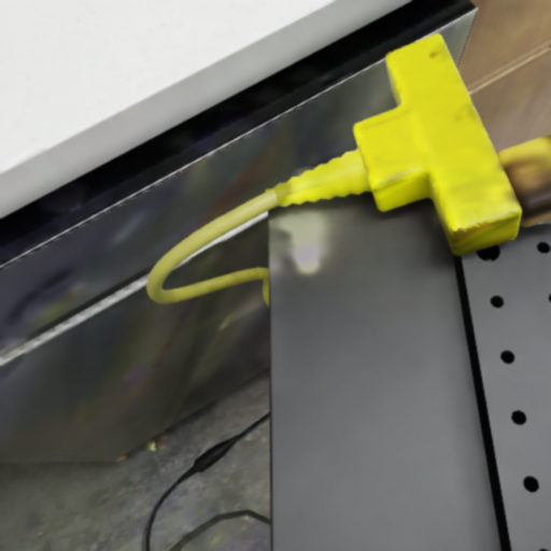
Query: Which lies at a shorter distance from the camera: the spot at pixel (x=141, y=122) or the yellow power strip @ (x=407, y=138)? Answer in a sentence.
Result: The yellow power strip @ (x=407, y=138) is nearer the lens.
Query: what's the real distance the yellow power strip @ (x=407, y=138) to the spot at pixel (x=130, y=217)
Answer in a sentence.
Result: My estimate is 196 millimeters.
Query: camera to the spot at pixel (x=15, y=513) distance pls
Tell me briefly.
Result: Roughly 1033 millimeters from the viewpoint.
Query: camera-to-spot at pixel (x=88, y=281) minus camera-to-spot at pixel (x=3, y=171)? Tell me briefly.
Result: by 114 millimeters
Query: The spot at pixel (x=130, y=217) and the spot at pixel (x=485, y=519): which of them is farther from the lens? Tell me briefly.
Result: The spot at pixel (x=130, y=217), I'd say.
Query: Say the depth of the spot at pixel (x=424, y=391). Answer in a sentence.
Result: Its depth is about 225 millimeters.
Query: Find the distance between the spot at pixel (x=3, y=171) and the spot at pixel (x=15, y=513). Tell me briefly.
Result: Approximately 1027 millimeters.
